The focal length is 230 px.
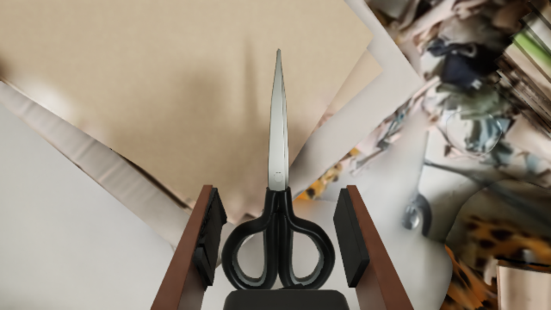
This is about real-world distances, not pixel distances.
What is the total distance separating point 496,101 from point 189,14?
0.953 feet

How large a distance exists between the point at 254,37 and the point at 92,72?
0.113 metres

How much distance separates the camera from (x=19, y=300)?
1.049ft

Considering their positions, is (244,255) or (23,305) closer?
(244,255)

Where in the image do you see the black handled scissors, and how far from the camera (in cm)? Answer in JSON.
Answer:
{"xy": [277, 232], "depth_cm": 12.8}

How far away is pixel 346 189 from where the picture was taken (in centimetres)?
11.1

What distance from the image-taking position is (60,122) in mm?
172

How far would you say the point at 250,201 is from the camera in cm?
18.4

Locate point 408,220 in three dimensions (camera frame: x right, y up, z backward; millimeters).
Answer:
(149, -74, -262)

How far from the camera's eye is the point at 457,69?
0.230 metres

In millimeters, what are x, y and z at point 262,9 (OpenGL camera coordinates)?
(-9, 97, -155)

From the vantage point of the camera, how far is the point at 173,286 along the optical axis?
0.077 metres

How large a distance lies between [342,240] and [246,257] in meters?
0.205

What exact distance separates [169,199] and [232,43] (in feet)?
0.421

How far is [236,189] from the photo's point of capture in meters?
0.181

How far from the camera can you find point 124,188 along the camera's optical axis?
185 mm

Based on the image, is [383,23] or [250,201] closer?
[250,201]

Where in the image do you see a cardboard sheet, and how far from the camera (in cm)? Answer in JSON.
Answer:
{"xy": [371, 66], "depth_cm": 17.0}

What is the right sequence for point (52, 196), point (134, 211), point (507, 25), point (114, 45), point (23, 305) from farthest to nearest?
1. point (23, 305)
2. point (52, 196)
3. point (507, 25)
4. point (134, 211)
5. point (114, 45)
